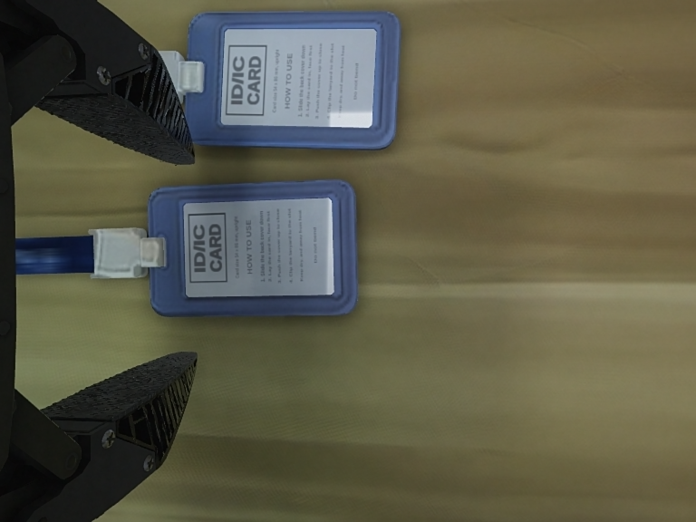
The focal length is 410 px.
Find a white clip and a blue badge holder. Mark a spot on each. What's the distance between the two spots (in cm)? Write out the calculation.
White clip: pixel (110, 250), depth: about 21.7 cm
Blue badge holder: pixel (246, 251), depth: about 21.3 cm
Difference in the image plane: about 7.3 cm
Depth difference = 21.7 - 21.3 = 0.4 cm
Distance = sqrt(difference in the image plane^2 + depth difference^2) = sqrt(7.3^2 + 0.4^2) = 7.3 cm
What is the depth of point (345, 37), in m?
0.207
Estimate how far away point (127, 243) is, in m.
0.216
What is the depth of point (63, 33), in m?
0.100
